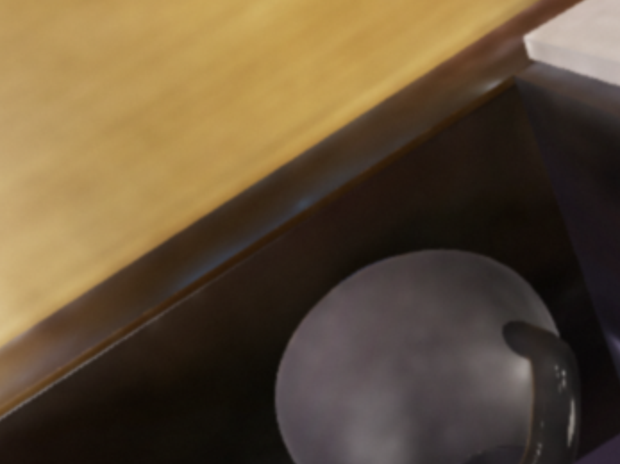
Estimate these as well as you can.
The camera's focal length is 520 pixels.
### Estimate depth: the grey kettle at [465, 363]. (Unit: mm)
Roughly 164 millimeters from the viewpoint.

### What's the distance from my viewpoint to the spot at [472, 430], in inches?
That's 6.3 inches.

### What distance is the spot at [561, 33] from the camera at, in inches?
I'd say 7.3 inches.

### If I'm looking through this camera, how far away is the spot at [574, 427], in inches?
Around 5.7 inches.

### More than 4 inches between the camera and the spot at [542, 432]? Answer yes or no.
Yes

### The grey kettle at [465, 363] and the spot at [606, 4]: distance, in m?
approx 0.145 meters

